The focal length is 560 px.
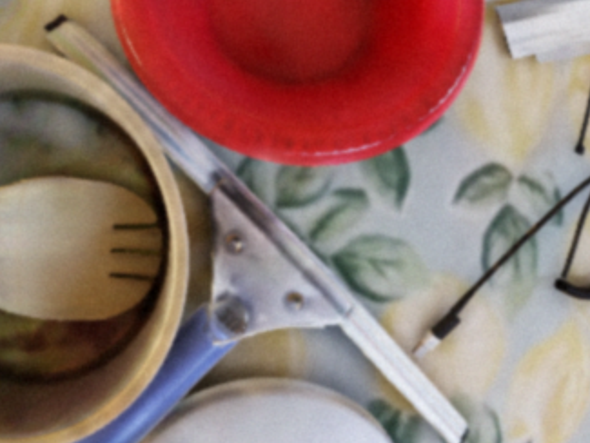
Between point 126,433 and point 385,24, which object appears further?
point 385,24

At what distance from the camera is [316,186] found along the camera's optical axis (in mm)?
259

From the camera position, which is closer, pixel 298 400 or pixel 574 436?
pixel 298 400

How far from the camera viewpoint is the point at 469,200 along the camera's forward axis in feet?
0.897

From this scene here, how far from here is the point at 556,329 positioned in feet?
0.956

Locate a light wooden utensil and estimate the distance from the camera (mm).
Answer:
(49, 226), 222 mm

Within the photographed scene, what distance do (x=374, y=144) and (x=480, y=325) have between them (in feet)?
0.423

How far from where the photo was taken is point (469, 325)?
282 millimetres

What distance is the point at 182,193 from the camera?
0.251m

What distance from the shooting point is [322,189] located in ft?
0.853

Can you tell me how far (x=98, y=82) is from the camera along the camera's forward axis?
186mm

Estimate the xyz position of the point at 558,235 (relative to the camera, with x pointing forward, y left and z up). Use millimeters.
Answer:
(285, -146, -4)

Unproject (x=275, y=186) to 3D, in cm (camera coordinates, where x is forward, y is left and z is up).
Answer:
(25.8, 0.9, 1.6)

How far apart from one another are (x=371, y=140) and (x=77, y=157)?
0.132 m

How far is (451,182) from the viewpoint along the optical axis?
27.1cm

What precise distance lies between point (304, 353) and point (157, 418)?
0.080 metres

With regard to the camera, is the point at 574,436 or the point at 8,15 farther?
the point at 574,436

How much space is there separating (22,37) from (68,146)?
5.9cm
